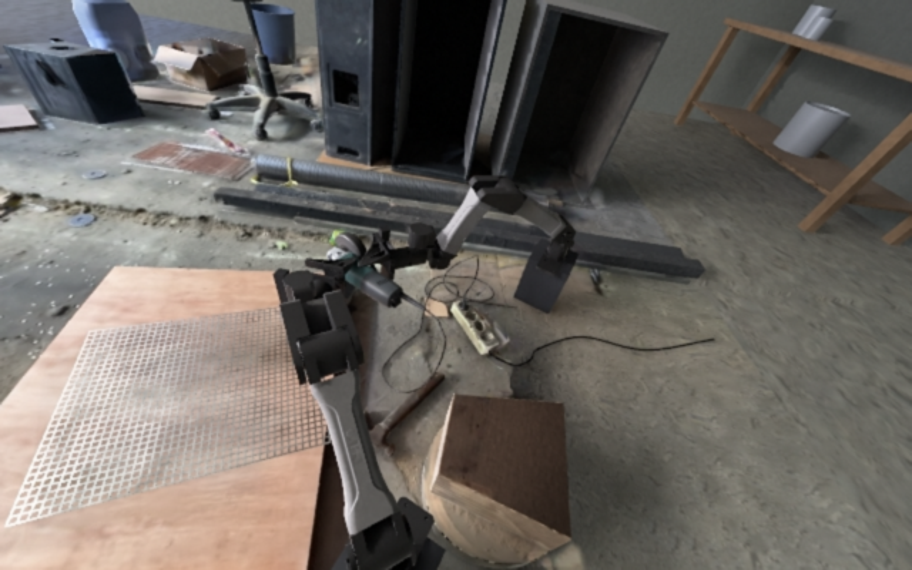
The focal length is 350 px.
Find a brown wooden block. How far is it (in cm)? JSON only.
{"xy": [489, 475], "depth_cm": 67.8}
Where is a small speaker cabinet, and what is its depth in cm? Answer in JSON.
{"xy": [106, 89], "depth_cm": 154.9}
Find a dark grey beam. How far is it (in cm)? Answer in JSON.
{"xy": [274, 190], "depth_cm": 136.0}
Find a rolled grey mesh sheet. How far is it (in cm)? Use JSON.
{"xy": [335, 177], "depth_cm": 147.2}
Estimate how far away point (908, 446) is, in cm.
109.1
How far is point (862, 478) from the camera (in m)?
0.989
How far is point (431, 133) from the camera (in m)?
2.105
